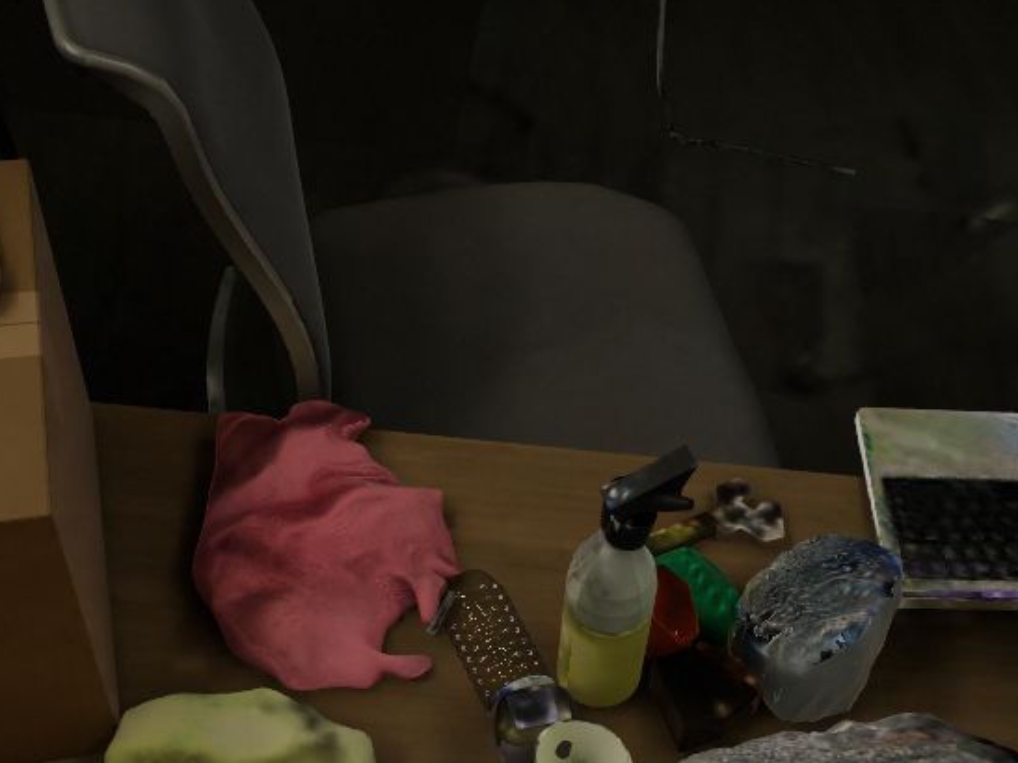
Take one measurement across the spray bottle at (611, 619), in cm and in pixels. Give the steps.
Actual size ≈ 6.3 cm
Endpoints: (563, 612), (649, 626)
Apparent size = √((649 − 563)² + (626 − 612)²) = 87 px
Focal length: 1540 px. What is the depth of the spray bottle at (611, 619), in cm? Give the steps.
Distance = focal length × actual size / apparent size = 1540 × 6.3 / 87 = 111.5 cm
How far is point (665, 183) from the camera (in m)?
2.766
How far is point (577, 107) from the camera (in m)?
2.881
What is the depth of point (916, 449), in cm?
137.6
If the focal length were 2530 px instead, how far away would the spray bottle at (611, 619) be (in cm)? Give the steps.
Distance = focal length × actual size / apparent size = 2530 × 6.3 / 87 = 183.2 cm
